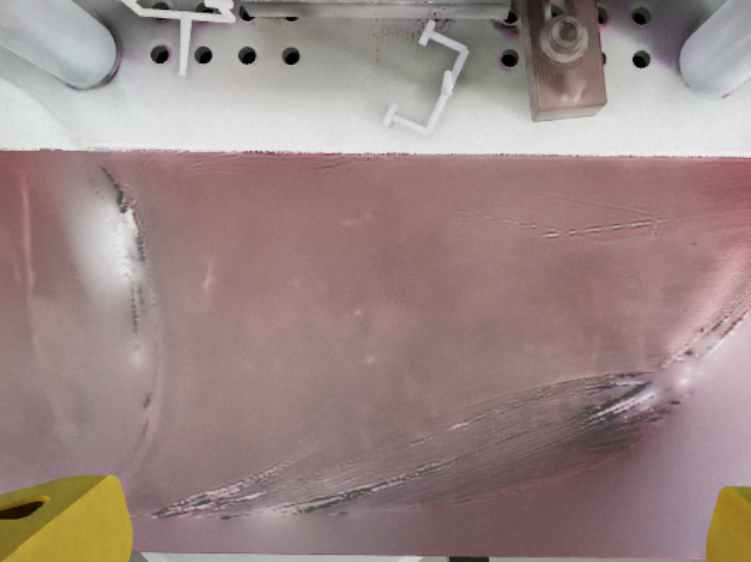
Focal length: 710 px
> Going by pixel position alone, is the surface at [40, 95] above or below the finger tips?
above
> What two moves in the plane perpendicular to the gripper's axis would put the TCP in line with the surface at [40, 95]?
224 mm to the left / 28 mm down
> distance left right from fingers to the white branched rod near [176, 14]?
143 mm to the left
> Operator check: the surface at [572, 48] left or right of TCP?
right
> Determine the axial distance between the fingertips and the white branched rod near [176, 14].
around 353 mm
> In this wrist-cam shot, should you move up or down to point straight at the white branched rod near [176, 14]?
up
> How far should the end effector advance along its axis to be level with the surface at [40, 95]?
around 336 mm
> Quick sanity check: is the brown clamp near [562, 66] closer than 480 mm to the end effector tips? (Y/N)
Y
